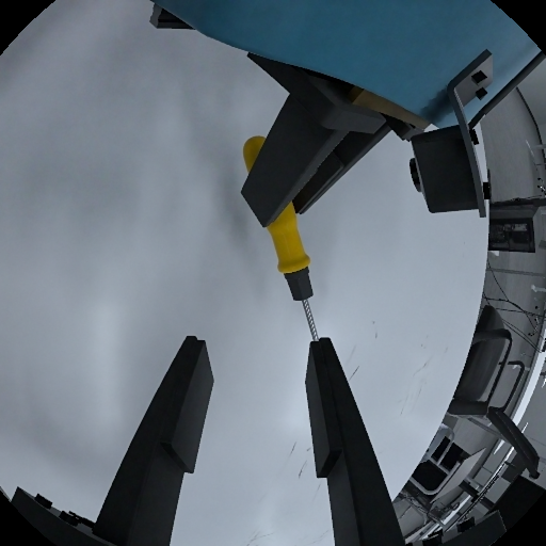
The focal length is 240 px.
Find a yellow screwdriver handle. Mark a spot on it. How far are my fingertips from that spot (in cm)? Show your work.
Where the fingertips would meet: at (258, 363), depth ≈ 8.4 cm
Yellow screwdriver handle: at (287, 224), depth ≈ 12.1 cm
Forward = object depth - fingertip depth = 12.1 - 8.4 = 3.7 cm
Right of the fingertips ≈ 1.3 cm
Down from the fingertips ≈ -5.8 cm
Distance = sqrt(forward^2 + right^2 + down^2) = sqrt(3.7^2 + 1.3^2 + (-5.8)^2) = 7.0 cm
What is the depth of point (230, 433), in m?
0.189
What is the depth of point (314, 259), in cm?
19.6
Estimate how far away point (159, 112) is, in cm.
14.6
